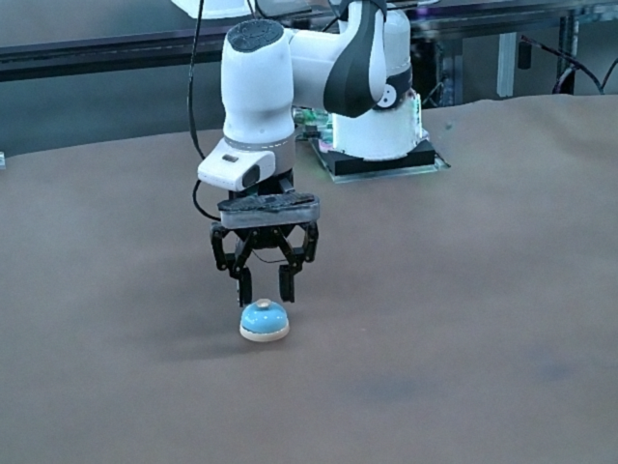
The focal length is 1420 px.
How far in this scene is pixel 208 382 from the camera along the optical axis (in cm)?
178.2

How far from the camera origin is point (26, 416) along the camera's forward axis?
172.1 centimetres

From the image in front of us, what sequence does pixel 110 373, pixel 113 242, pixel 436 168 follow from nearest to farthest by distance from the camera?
1. pixel 110 373
2. pixel 113 242
3. pixel 436 168

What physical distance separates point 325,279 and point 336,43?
40.0cm

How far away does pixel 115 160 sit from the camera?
2.387m

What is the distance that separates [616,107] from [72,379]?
4.012 feet

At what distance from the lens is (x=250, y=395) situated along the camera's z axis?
175.4 cm

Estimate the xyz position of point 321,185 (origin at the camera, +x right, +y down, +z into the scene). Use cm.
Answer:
(1.9, -7.6, 229.2)

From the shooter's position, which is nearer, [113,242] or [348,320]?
[348,320]

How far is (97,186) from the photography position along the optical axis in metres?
2.300

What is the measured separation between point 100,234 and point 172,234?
108 millimetres

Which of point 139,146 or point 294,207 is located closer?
point 294,207

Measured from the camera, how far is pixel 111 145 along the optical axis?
8.019 feet

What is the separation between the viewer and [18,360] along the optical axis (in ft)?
6.019

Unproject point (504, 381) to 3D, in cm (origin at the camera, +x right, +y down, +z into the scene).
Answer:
(24.4, 18.6, 177.5)

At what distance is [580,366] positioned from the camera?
180.1cm

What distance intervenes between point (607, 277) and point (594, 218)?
18.5 centimetres
